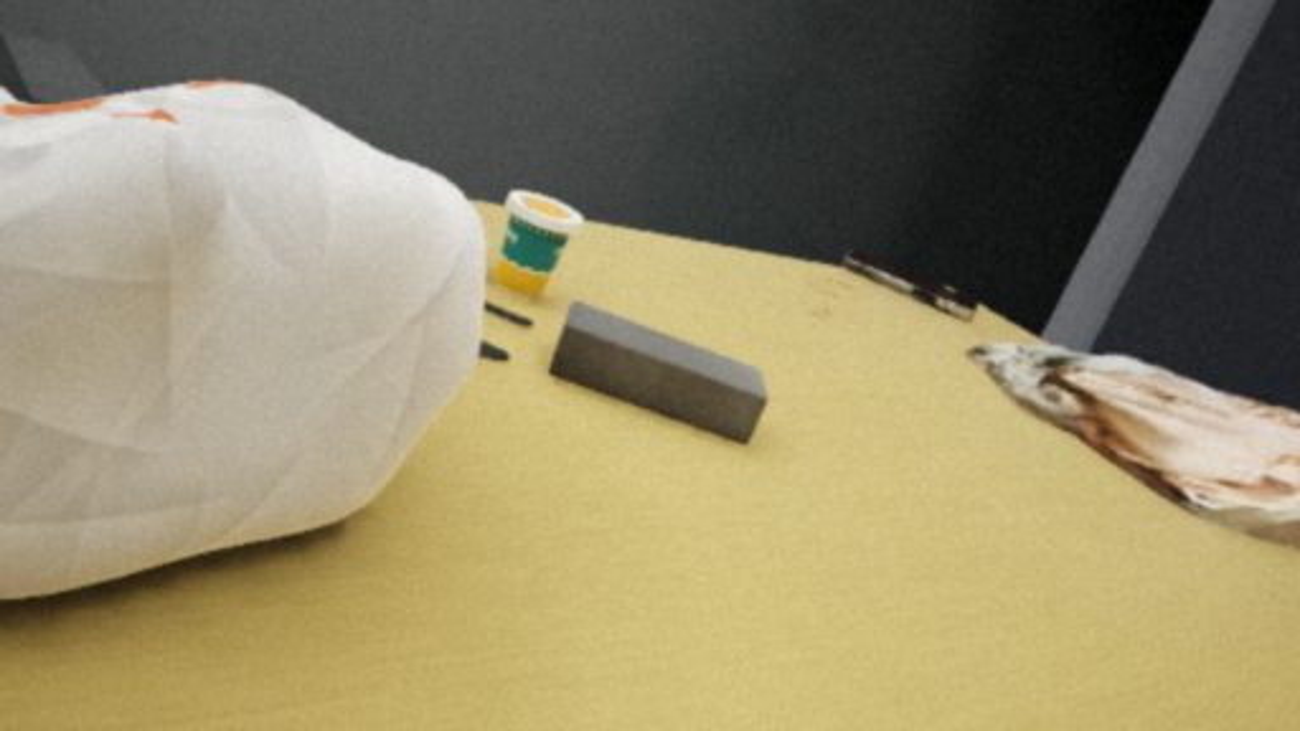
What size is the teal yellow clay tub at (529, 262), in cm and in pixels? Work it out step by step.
True size ≈ 3.8 cm
Opposite edges: (500, 248), (555, 268)
Size in pixels = √((555 − 500)² + (268 − 248)²) = 59 px
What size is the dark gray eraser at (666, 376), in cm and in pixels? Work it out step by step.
True size ≈ 12.1 cm
Opposite edges: (558, 336), (761, 411)
Size in pixels = √((761 − 558)² + (411 − 336)²) = 216 px
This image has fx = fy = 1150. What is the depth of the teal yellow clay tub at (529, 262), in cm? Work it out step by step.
Distance = focal length × true size ÷ size in pixels = 1150 × 3.8 ÷ 59 = 74.1 cm
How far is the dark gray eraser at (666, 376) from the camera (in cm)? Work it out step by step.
Distance = focal length × true size ÷ size in pixels = 1150 × 12.1 ÷ 216 = 64.4 cm
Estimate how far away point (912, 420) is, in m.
0.821
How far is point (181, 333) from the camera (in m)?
0.292
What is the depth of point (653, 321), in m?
0.811
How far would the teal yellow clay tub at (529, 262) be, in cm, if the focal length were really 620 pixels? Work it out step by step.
Distance = focal length × true size ÷ size in pixels = 620 × 3.8 ÷ 59 = 39.9 cm
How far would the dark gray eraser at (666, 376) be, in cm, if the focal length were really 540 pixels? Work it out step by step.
Distance = focal length × true size ÷ size in pixels = 540 × 12.1 ÷ 216 = 30.2 cm
